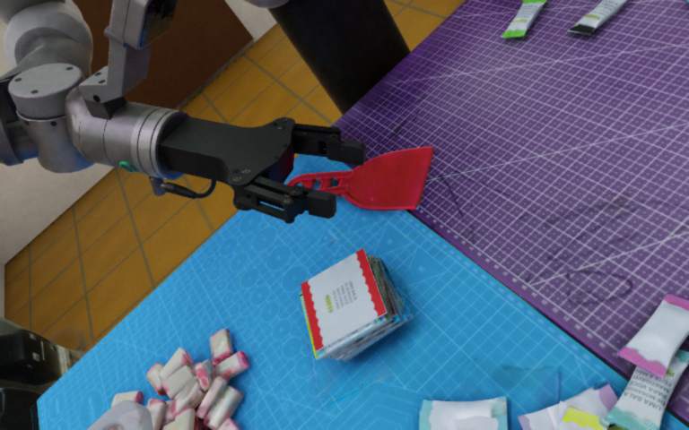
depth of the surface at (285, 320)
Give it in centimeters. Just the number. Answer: 51.0
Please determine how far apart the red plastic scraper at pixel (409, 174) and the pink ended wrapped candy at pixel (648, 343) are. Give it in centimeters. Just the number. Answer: 26.9
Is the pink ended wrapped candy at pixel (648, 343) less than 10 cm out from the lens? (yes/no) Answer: no
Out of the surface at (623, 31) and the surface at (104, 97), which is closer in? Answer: surface at (104, 97)
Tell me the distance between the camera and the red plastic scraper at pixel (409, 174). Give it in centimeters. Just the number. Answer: 53.7
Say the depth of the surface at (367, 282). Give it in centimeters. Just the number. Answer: 43.5
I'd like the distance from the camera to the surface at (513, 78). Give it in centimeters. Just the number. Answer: 54.9
